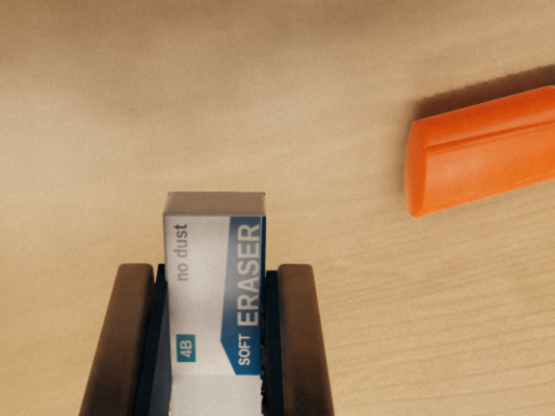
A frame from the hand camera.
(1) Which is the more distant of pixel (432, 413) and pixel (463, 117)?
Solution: pixel (432, 413)
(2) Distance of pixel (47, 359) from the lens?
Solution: 8.4 inches
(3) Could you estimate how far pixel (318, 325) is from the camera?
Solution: 4.7 inches
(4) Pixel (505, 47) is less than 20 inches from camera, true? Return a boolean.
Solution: true
